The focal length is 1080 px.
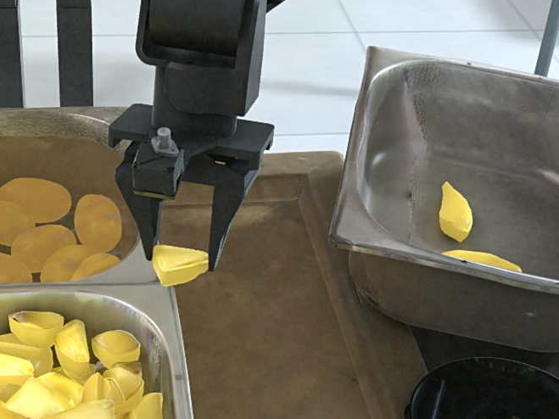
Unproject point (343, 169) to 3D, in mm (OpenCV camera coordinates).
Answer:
(54, -34, 901)

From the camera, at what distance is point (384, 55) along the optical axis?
1.067 m

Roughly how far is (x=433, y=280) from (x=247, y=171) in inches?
8.47

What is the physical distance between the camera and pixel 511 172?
110.7 centimetres

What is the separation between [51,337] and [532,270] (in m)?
0.449

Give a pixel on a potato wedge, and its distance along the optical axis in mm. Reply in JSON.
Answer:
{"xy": [178, 270], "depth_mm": 744}

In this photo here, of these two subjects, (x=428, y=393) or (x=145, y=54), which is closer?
(x=145, y=54)

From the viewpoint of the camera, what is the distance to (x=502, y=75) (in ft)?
3.508

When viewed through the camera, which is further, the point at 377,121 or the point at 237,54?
the point at 377,121

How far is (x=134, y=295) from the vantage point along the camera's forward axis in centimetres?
78.3

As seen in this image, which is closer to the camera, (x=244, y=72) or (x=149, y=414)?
(x=244, y=72)

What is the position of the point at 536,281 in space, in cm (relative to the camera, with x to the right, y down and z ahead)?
(19.4, 5.4, 82.1)

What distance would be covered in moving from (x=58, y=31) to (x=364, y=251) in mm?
726

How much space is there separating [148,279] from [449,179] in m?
0.395

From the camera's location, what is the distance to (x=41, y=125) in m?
0.993

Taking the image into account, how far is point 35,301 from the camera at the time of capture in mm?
779

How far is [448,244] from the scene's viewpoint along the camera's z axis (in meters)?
1.000

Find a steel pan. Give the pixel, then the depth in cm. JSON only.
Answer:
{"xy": [535, 171], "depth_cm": 110.7}

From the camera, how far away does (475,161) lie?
1110 mm
